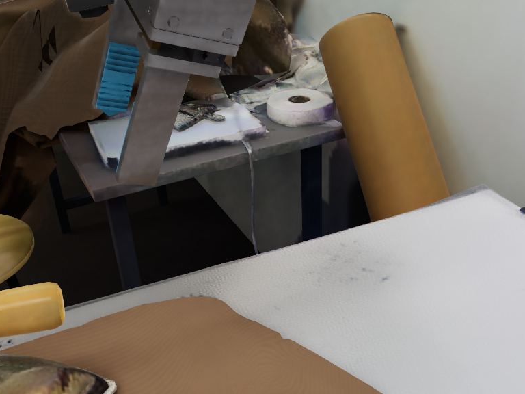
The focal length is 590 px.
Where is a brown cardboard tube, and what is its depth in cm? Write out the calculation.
Position in the image: (398, 121)
Edge pixels: (342, 126), (418, 101)
Size in pixels = √((418 - 342)² + (126 - 101)²) = 80 px
Real size ≈ 12.7 cm
Distance = focal length × real size / size in pixels = 590 × 12.7 / 80 = 93.7 cm
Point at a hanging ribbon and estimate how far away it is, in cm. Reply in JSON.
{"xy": [249, 152], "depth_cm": 96.2}
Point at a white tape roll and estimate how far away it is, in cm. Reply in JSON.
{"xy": [285, 103], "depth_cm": 107.4}
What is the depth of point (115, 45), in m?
0.374
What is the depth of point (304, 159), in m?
1.131
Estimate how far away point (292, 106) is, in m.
1.059
